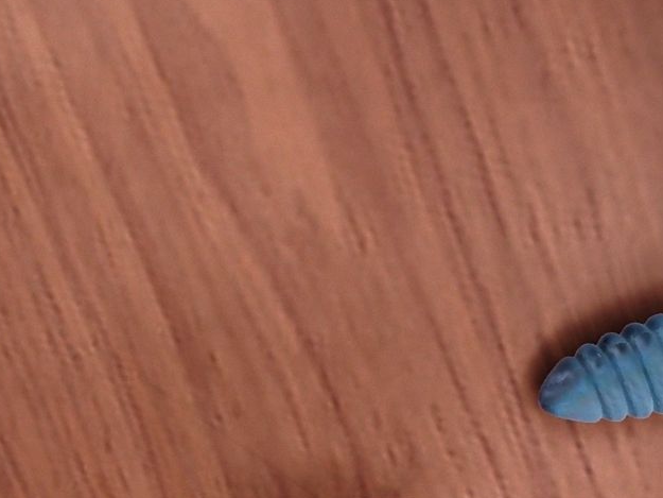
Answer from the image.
Prompt: distance from camera to pixel column 23, row 205 in millimetres?
Response: Pixel column 23, row 205 appears at a camera distance of 160 mm.

Prompt: From pixel column 385, row 485, how far is pixel column 23, row 205 in millimetres?
Response: distance from pixel column 385, row 485 to pixel column 23, row 205 is roughly 106 mm

Prompt: Give me the depth of pixel column 159, row 379. I need it in millimetres.
Response: Along the camera's viewing axis, pixel column 159, row 379 is 163 mm out.

Prompt: What's the distance from my viewpoint to pixel column 385, row 485 in millimetres?
Response: The scene depth at pixel column 385, row 485 is 165 mm.

Prompt: Please give distance of pixel column 591, row 154 from pixel column 168, row 66. I need it in millimetres.
Response: As the crow flies, pixel column 591, row 154 to pixel column 168, row 66 is 98 mm.

Prompt: Give the depth of pixel column 168, row 66 relative to the camera. I need it in millimetres.
Response: The picture puts pixel column 168, row 66 at a depth of 158 mm.

Prompt: How far back from the lens is pixel column 391, row 293 in millimetres?
Response: In this image, the depth of pixel column 391, row 293 is roughly 162 mm.

